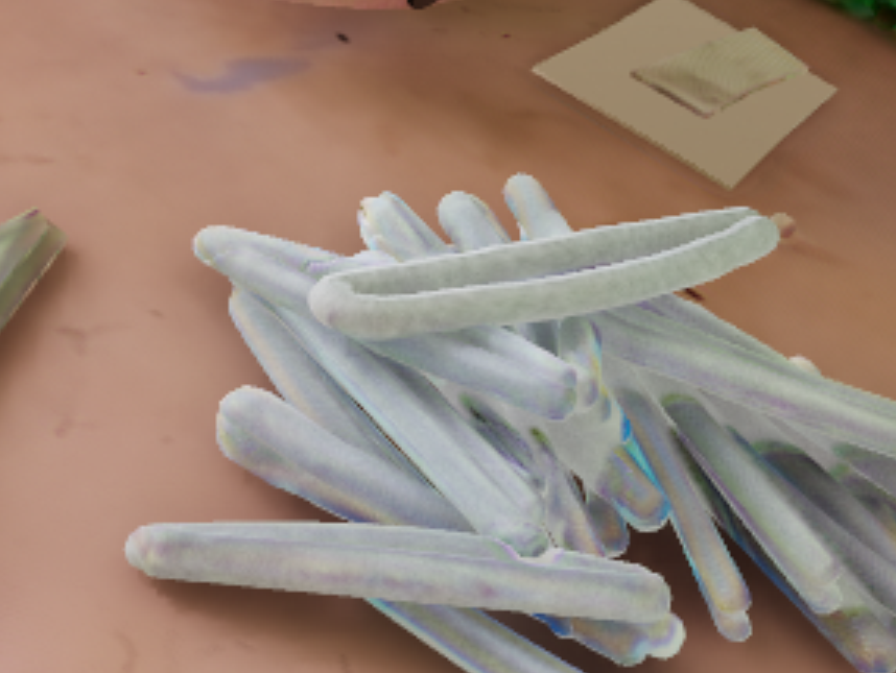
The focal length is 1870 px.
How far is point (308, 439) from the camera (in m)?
0.31
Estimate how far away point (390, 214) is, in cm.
36.0
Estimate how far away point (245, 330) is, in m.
0.34
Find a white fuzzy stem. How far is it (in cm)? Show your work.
Pixel: (452, 558)
Edge pixels: (128, 538), (667, 587)
Apparent size = √((667 − 128)² + (587 − 538)²) = 541 px
Actual size ≈ 8.5 cm
Distance from the camera = focal length × actual size ÷ apparent size = 1870 × 8.5 ÷ 541 = 29.4 cm
